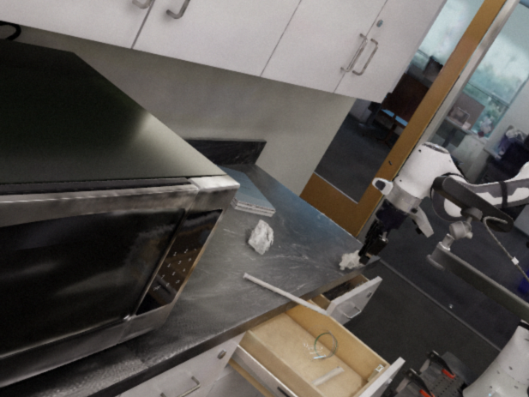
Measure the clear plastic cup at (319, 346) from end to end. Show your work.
Actual span ~ 10.0 cm
Opposite edges: (310, 327), (326, 359)
Span in pixels = sqrt((326 - 310)**2 + (359 - 327)**2) = 36 px
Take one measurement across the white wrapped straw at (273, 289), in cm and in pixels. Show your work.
Actual span ~ 23.8 cm
Opposite edges: (243, 275), (327, 314)
Span in pixels = sqrt((327 - 243)**2 + (314 - 275)**2) = 93 px
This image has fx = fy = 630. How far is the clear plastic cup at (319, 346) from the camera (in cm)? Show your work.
Distance from the camera = focal length * actual span / span in pixels = 630 * 10.0 / 36 = 175.0 cm
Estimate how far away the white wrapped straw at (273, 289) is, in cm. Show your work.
Distance from the camera = focal length * actual span / span in pixels = 630 * 23.8 / 93 = 161.2 cm
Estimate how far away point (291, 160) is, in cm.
269.4
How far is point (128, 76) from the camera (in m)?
1.57
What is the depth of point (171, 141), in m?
1.09
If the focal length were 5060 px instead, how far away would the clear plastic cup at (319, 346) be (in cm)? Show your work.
Distance from the camera = focal length * actual span / span in pixels = 5060 * 10.0 / 36 = 1405.6 cm
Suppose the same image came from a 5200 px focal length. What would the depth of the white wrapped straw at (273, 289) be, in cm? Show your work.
Distance from the camera = focal length * actual span / span in pixels = 5200 * 23.8 / 93 = 1330.8 cm
